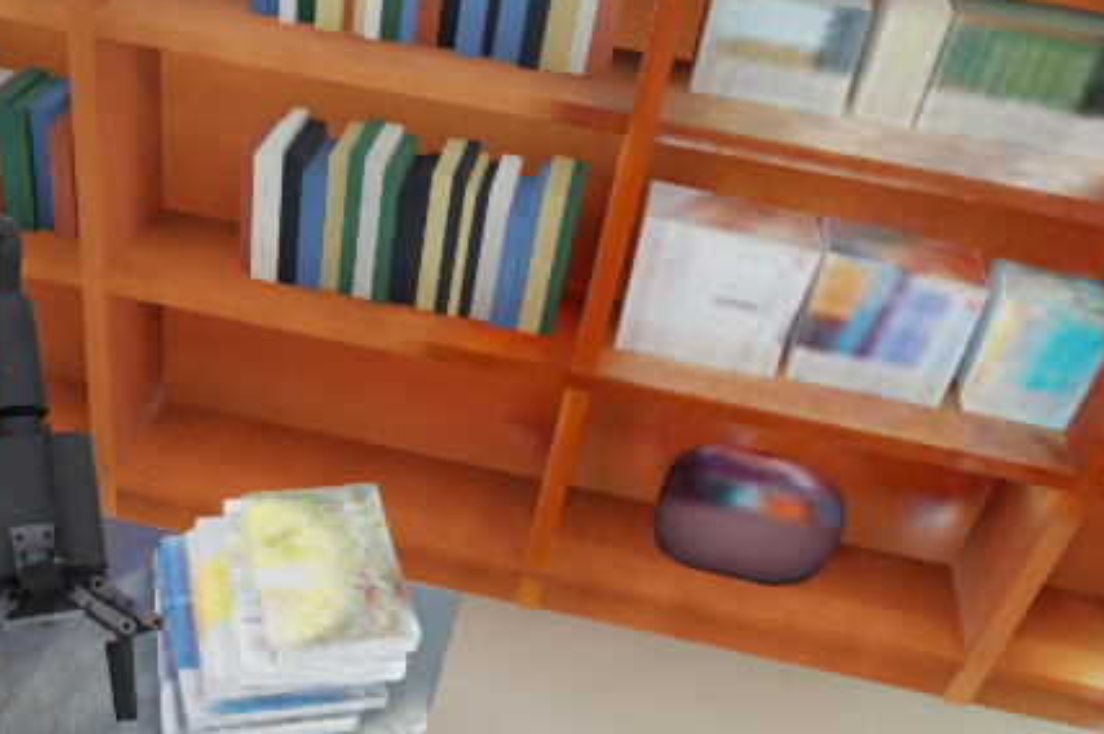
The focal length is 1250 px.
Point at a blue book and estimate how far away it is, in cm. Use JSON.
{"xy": [368, 693], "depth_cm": 109.2}
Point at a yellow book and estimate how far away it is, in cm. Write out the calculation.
Pixel: (316, 559)
Edge pixels: (256, 585), (395, 560)
Size in the image = √((395 − 256)² + (585 − 560)²) = 141 px
Physical size ≈ 12.7 cm
Depth = focal length × physical size ÷ size in the image = 1250 × 12.7 ÷ 141 = 112.6 cm
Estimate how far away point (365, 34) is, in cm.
181.2
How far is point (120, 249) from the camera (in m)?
2.12
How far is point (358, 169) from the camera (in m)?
1.95
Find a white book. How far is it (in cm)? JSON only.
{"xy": [244, 624], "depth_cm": 106.4}
